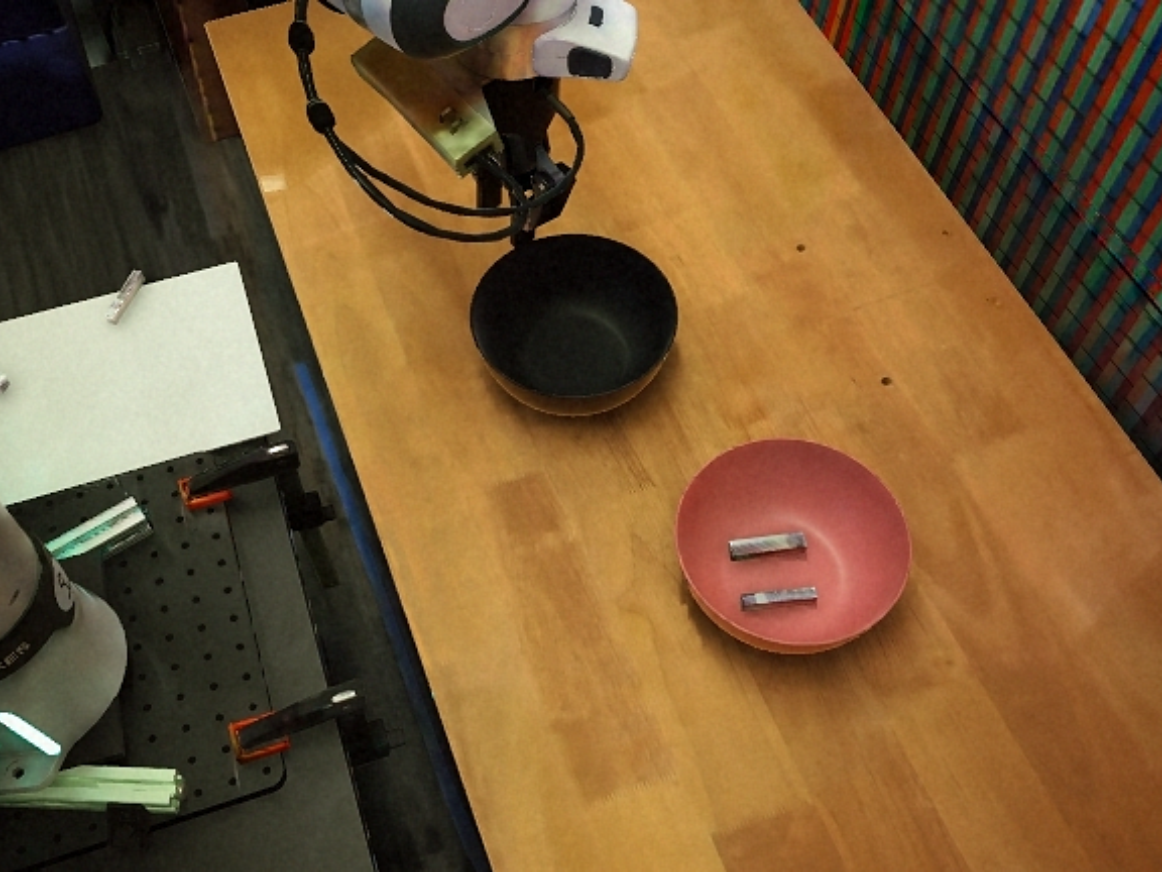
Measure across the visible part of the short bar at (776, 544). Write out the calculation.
Physical size: about 6.1 cm
Edges: (728, 551), (806, 541)
Apparent size = sqrt((806 - 728)^2 + (551 - 541)^2) = 79 px
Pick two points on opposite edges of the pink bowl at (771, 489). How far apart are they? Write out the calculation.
Physical size: about 17.0 cm
Edges: (675, 546), (911, 546)
Apparent size = 911 - 675 = 236 px
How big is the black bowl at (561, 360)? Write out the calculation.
Physical size: about 17.2 cm
Edges: (470, 324), (677, 324)
Apparent size = 677 - 470 = 207 px
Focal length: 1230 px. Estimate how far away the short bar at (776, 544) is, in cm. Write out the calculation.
Distance = focal length * physical size / apparent size = 1230 * 6.1 / 79 = 95.0 cm
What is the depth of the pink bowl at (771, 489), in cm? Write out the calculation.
Distance = focal length * physical size / apparent size = 1230 * 17.0 / 236 = 88.6 cm
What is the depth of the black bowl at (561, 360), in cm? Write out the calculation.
Distance = focal length * physical size / apparent size = 1230 * 17.2 / 207 = 102.2 cm
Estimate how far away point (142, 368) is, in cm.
110.4
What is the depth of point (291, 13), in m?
1.32
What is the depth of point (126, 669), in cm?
94.2
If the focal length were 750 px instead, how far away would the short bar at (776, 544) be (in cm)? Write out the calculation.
Distance = focal length * physical size / apparent size = 750 * 6.1 / 79 = 57.9 cm
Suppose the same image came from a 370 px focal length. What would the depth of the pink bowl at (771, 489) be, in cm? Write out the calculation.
Distance = focal length * physical size / apparent size = 370 * 17.0 / 236 = 26.7 cm
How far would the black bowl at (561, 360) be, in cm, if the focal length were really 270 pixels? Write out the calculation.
Distance = focal length * physical size / apparent size = 270 * 17.2 / 207 = 22.4 cm
